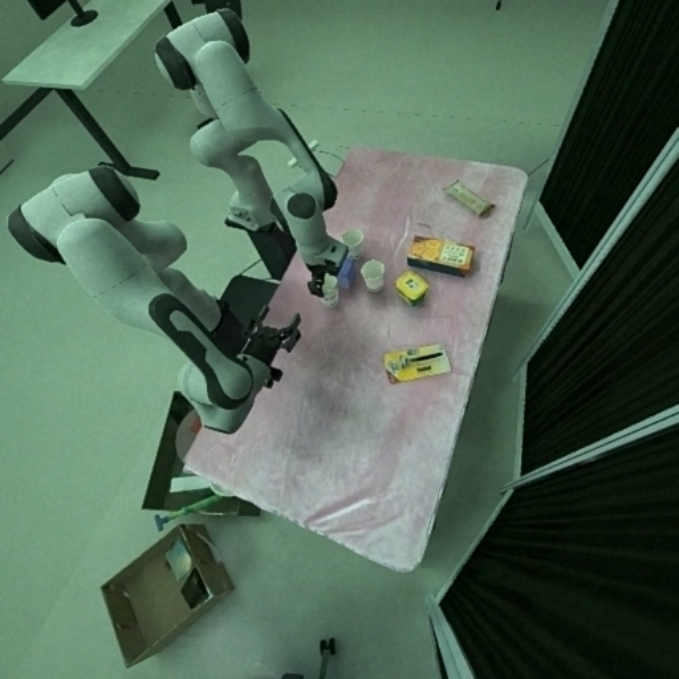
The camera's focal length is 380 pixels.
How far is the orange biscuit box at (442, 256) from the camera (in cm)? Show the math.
Real size ≈ 19.9 cm
Opposite edges: (409, 249), (470, 262)
Size in the image = √((470 - 409)² + (262 - 249)²) = 62 px
Depth = focal length · real size / size in the image = 380 · 19.9 / 62 = 122.0 cm
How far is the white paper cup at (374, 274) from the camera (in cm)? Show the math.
Real size ≈ 9.6 cm
Opposite edges: (369, 261), (380, 288)
Size in the image = √((380 - 369)² + (288 - 261)²) = 29 px
Depth = focal length · real size / size in the image = 380 · 9.6 / 29 = 125.8 cm
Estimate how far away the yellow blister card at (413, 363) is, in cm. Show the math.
Real size ≈ 18.7 cm
Opposite edges: (386, 369), (448, 356)
Size in the image = √((448 - 386)² + (369 - 356)²) = 63 px
Depth = focal length · real size / size in the image = 380 · 18.7 / 63 = 112.8 cm
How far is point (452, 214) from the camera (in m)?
1.355
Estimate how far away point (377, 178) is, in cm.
149.8
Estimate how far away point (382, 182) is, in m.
1.484
